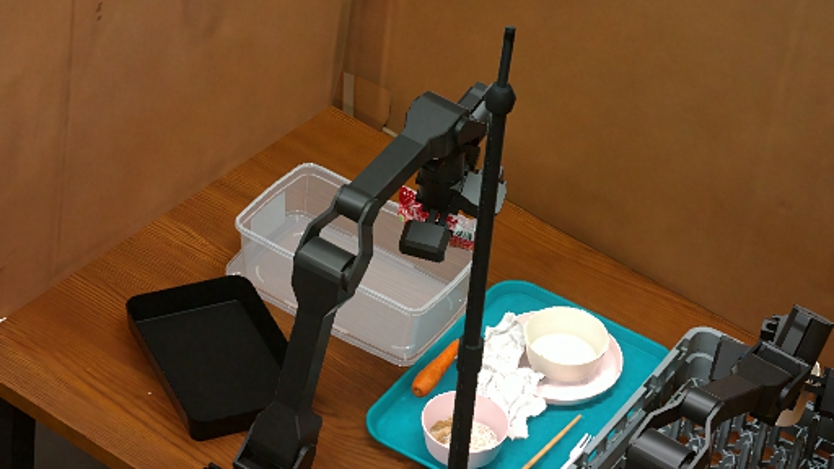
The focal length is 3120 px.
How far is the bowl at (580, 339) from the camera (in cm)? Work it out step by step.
Real size ≈ 11.8 cm
Edges: (524, 343), (608, 343)
Size in the image = 608 − 524 = 84 px
Distance = focal length × real size / size in the image = 3120 × 11.8 / 84 = 438.3 cm
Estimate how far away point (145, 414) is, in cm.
420.2
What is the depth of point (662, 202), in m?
4.435
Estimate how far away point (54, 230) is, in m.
4.308
